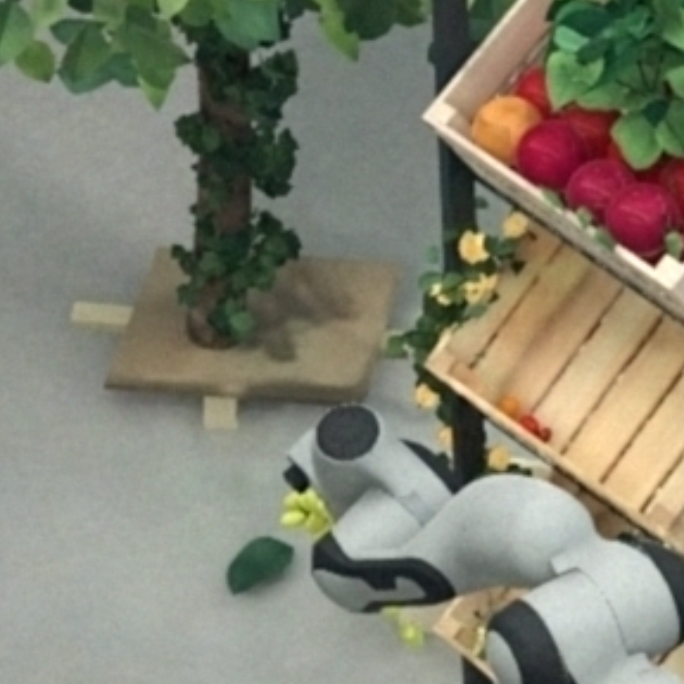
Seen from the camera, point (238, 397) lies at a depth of 521 cm.
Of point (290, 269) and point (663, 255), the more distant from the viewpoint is point (290, 269).
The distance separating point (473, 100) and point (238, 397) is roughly 165 cm.
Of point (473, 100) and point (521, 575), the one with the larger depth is point (473, 100).
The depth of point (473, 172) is 371 cm.
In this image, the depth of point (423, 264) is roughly 555 cm.
